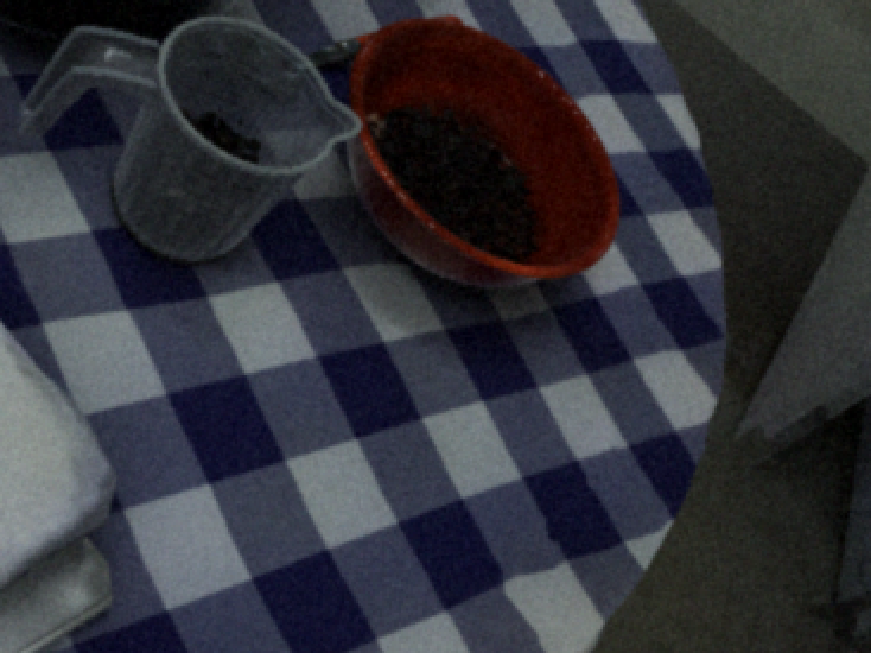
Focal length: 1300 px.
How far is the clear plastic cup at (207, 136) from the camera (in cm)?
53.2
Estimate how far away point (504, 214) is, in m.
0.710
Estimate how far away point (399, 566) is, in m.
0.579
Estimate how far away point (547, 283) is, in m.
0.725
